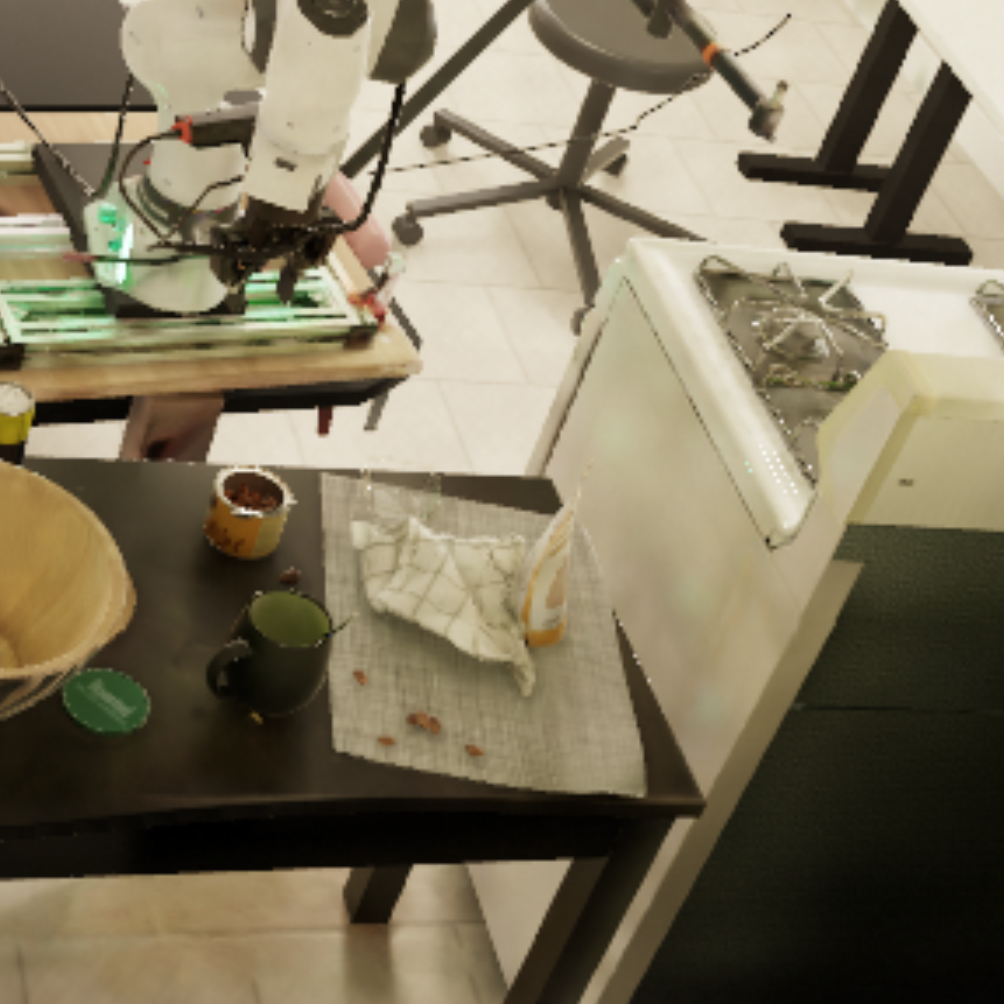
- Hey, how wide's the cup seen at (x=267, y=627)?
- 0.11 m
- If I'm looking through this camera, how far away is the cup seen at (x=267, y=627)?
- 2.41 m
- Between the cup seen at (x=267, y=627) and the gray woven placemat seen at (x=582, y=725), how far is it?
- 0.35 m
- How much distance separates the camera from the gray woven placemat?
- 2.46 m
